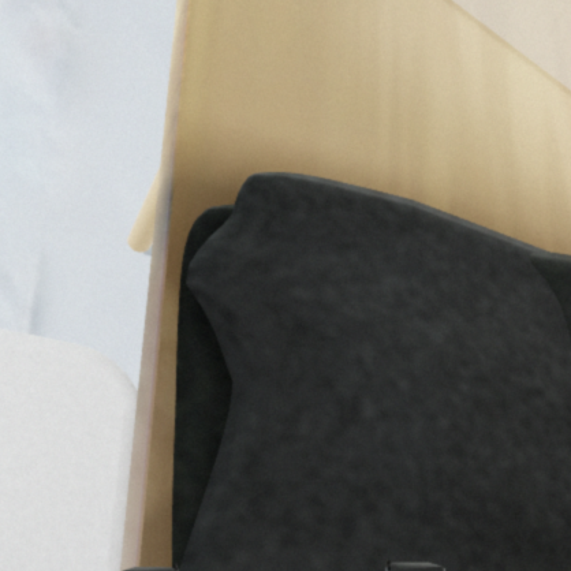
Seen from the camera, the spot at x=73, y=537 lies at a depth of 74.4 centimetres.
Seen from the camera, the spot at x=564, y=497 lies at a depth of 30.0 centimetres.
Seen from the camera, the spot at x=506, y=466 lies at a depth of 29.5 centimetres.
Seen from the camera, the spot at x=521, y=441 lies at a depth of 30.2 centimetres.
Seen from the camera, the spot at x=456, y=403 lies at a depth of 29.7 centimetres.
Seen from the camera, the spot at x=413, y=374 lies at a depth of 29.6 centimetres.
